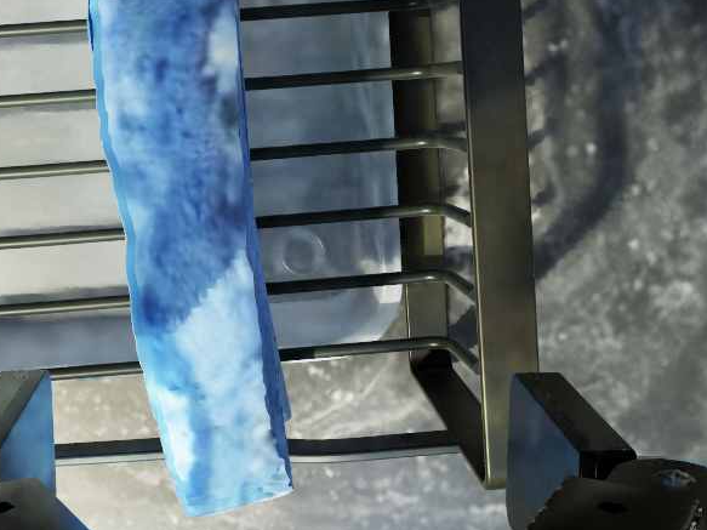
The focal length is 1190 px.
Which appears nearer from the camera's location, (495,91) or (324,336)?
(495,91)

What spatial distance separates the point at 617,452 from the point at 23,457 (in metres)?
0.070

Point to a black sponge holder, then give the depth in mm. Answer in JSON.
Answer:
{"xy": [500, 85], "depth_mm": 208}

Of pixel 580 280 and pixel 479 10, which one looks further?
pixel 580 280

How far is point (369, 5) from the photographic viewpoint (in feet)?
0.852

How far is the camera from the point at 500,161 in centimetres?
21.0

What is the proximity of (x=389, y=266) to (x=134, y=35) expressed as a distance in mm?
106

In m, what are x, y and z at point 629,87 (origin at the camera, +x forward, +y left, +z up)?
(0.304, -0.069, 0.044)

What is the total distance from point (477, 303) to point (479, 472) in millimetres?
35

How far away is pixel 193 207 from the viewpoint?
0.203 metres

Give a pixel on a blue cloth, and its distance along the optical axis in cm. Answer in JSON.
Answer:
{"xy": [226, 337], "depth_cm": 20.2}

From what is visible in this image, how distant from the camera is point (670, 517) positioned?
0.314 ft

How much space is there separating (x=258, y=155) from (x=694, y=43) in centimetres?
11.8

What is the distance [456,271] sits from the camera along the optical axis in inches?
12.05

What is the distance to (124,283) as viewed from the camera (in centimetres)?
29.2

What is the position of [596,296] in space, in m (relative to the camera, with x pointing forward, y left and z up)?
(0.311, -0.062, -0.008)

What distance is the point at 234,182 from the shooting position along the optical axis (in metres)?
0.206

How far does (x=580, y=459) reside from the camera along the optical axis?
134 mm
